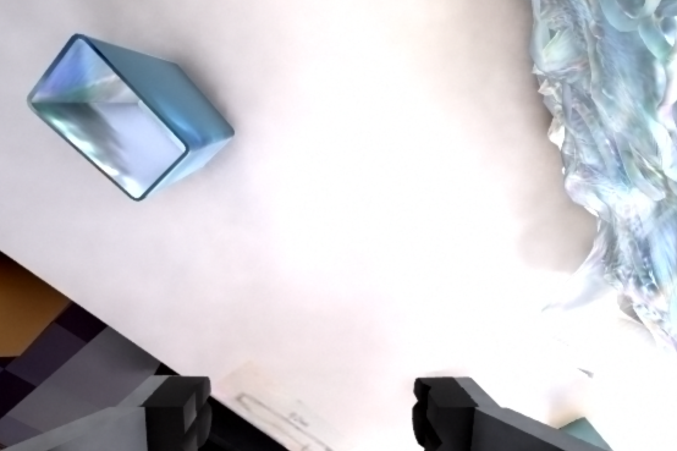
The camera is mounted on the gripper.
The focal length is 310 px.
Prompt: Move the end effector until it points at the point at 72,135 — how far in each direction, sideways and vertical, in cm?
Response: Shift it 8cm left and 8cm up.

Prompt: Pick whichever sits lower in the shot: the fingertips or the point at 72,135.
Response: In the shot, the fingertips appear lower than the point at 72,135.

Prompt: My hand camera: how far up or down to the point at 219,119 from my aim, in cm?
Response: Around 10cm up, I think.

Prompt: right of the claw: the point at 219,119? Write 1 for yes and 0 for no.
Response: 0

